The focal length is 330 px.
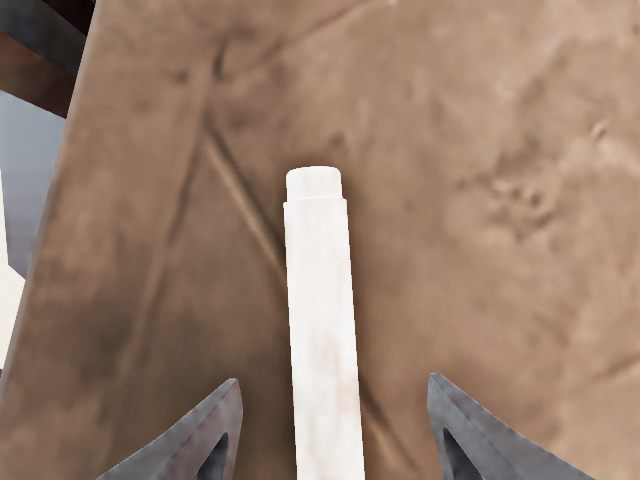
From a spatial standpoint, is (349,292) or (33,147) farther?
(33,147)

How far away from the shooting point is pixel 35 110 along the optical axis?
22.76 inches

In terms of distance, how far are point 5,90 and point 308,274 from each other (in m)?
0.399

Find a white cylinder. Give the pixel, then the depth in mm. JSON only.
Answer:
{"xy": [308, 218], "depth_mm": 107}

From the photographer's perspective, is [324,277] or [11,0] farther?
[11,0]

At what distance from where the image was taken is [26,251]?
1.903 feet

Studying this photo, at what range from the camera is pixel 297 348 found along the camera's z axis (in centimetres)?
11.0

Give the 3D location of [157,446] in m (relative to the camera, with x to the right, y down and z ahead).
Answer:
(-0.034, 0.043, 0.069)

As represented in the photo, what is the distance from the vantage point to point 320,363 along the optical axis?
0.349ft

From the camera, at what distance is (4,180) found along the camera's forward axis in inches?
22.86

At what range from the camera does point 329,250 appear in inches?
4.22

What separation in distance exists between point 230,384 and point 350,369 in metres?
0.038

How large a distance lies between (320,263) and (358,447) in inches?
2.50

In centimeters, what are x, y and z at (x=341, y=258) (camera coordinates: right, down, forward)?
(0.7, 0.6, 11.0)

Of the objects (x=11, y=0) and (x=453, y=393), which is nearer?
(x=453, y=393)

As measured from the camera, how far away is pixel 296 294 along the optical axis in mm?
110

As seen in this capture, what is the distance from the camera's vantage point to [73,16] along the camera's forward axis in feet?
1.179

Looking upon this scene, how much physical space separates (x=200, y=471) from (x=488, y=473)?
0.233 feet
